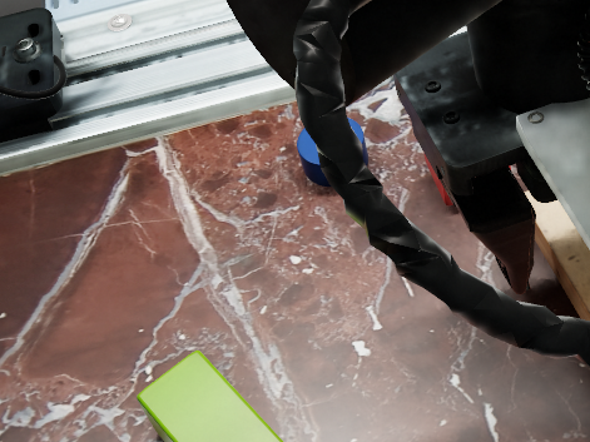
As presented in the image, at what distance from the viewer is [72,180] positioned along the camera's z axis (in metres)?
0.558

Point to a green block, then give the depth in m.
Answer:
(193,406), 0.431 m

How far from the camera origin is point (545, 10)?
34.0 centimetres

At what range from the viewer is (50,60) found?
1.906 feet

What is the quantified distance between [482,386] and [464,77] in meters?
0.124

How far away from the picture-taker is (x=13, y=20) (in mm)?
607

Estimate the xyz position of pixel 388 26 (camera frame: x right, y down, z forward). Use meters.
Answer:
(0.023, -0.048, 0.286)

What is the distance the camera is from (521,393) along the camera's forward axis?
1.444ft

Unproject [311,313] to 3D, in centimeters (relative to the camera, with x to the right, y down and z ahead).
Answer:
(0.7, 3.8, 48.3)

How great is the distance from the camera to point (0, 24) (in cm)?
60.7

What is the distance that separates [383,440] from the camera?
44.0cm

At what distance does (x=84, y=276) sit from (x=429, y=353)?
160 millimetres

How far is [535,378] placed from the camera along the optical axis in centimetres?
44.3

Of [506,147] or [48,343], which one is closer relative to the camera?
[506,147]

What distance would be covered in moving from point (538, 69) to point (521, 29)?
0.016 meters

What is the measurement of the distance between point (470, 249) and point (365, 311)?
5.2 cm

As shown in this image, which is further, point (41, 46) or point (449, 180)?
point (41, 46)

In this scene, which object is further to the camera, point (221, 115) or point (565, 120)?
point (221, 115)
